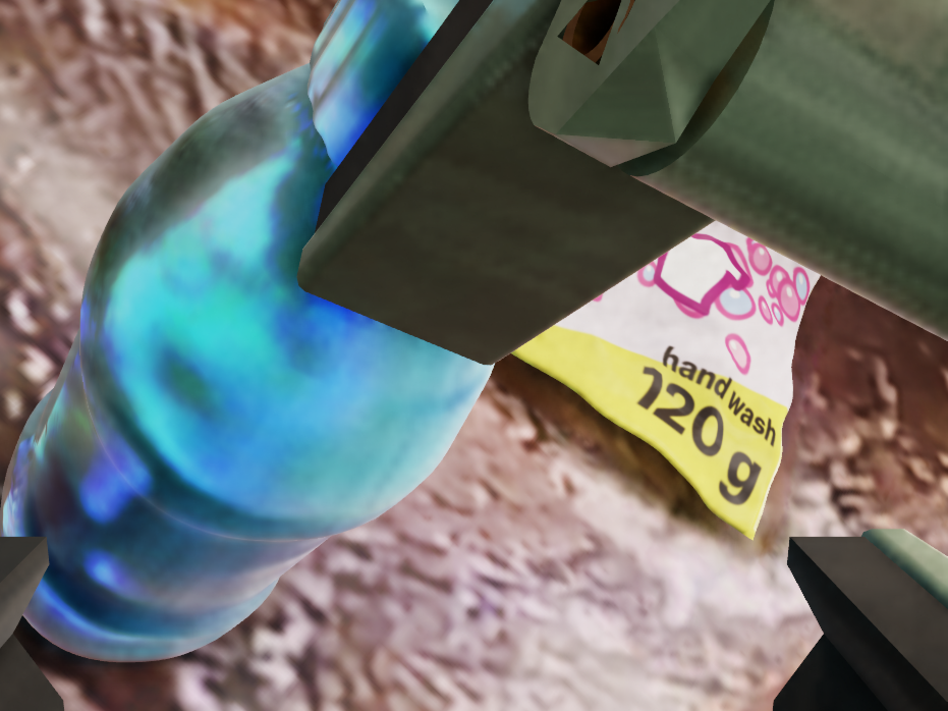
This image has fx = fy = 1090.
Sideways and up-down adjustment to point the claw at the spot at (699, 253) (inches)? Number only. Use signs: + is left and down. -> (-3.3, -0.8)
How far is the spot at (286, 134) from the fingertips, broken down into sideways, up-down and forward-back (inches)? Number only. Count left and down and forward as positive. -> (+0.6, -1.9, +0.3)
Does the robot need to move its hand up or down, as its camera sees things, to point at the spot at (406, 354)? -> up
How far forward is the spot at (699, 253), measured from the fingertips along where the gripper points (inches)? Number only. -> 8.5
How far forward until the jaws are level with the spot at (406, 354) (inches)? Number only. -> 0.3
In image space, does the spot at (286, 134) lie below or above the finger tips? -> above
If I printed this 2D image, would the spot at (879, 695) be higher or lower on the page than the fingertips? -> lower
